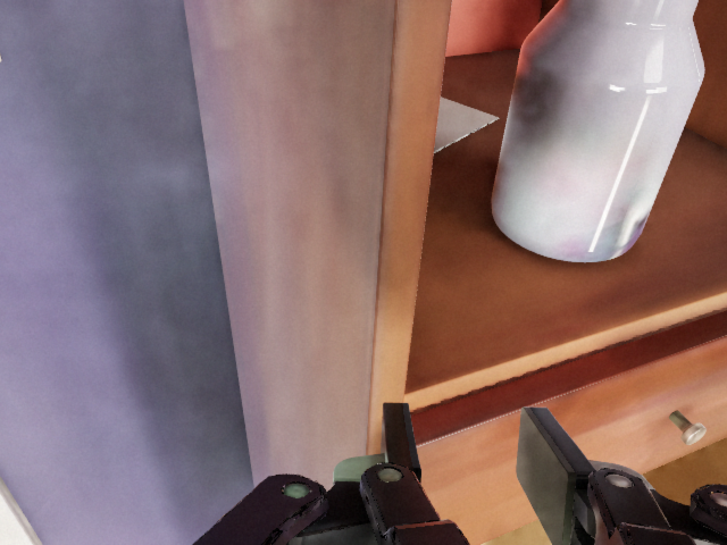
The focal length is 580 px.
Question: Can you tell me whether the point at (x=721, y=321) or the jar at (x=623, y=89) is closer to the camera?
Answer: the jar at (x=623, y=89)

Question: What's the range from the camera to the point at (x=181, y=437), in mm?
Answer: 807 millimeters

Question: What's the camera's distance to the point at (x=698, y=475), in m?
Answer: 0.521 meters

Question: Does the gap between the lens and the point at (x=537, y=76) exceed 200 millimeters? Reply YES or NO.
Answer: YES

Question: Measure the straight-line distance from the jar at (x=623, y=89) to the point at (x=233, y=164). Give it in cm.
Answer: 26.2 centimeters

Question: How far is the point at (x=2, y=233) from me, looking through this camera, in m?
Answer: 0.546 meters

